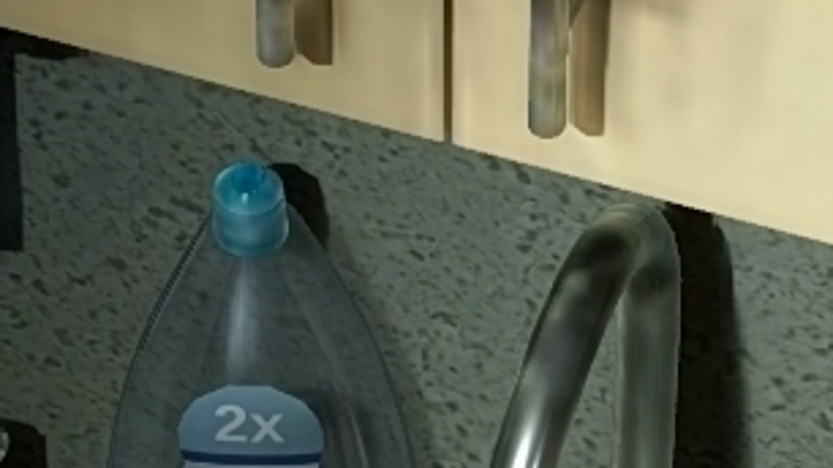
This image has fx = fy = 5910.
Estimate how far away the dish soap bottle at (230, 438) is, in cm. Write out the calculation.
Real size ≈ 12.1 cm
Edges: (112, 438), (411, 438)
Size in the image = 411 − 112 = 299 px
Depth = focal length × real size / size in the image = 5910 × 12.1 / 299 = 239.2 cm
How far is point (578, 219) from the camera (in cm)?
234.3
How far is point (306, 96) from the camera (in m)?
1.910
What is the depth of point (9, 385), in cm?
252.7
